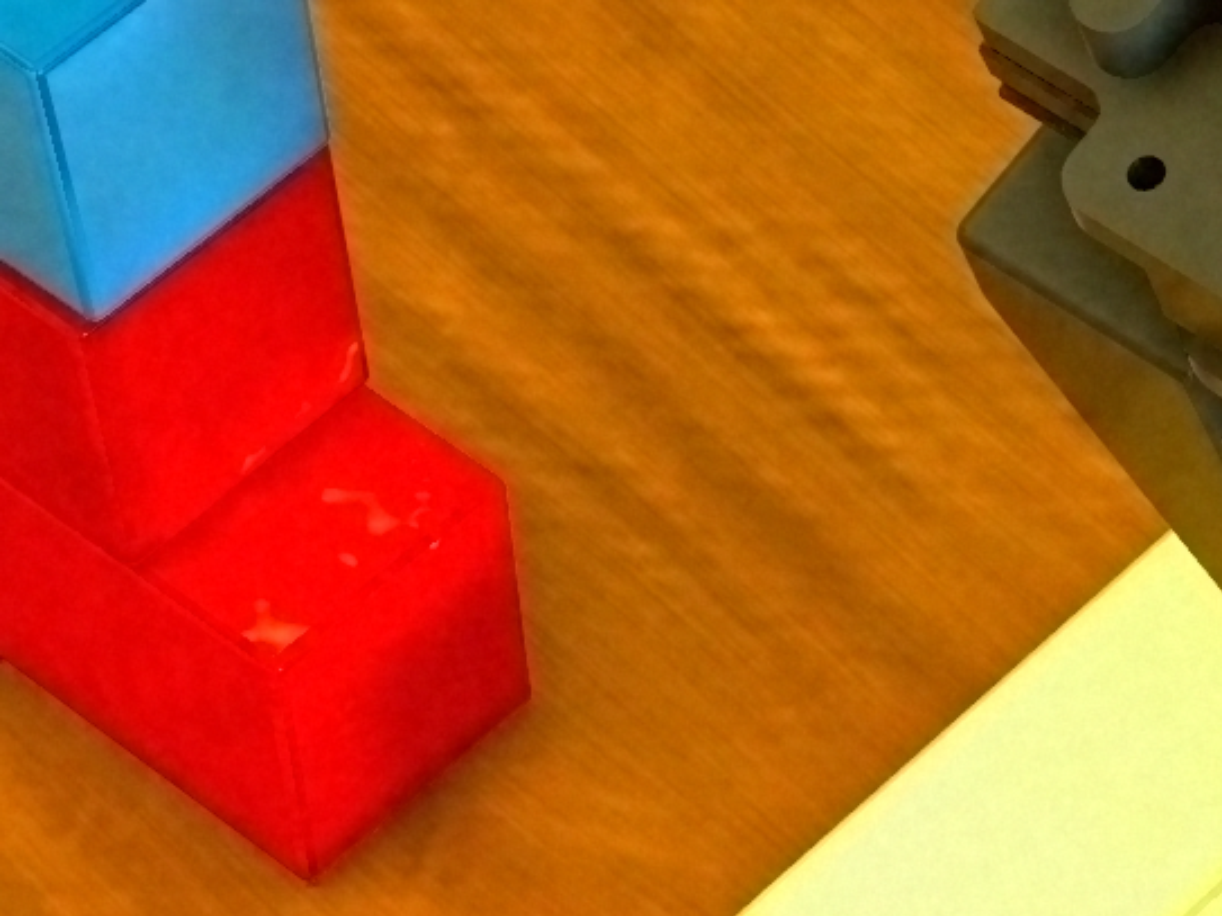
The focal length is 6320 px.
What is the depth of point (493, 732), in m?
0.570
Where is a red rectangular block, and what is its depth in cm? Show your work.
Location: (230, 683)
Endpoints: (139, 759), (400, 407)
Apparent span = sqrt((400 - 139)^2 + (759 - 407)^2) = 438 px
Actual span: about 4.1 cm
Distance = focal length * actual span / apparent span = 6320 * 4.1 / 438 = 59.2 cm
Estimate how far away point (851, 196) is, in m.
0.609
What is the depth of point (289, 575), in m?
0.543
